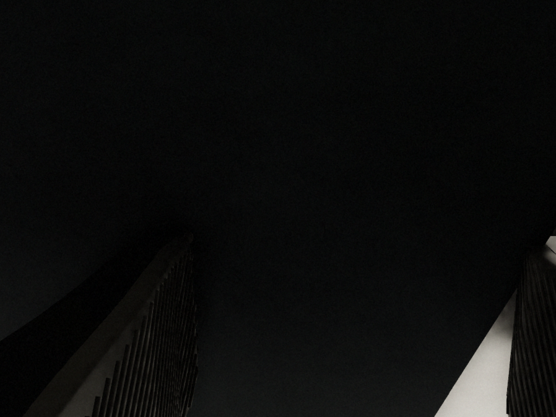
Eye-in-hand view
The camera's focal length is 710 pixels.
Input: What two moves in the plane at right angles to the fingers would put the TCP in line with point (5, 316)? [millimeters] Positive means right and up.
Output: [-49, -6]
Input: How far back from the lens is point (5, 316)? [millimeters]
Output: 101
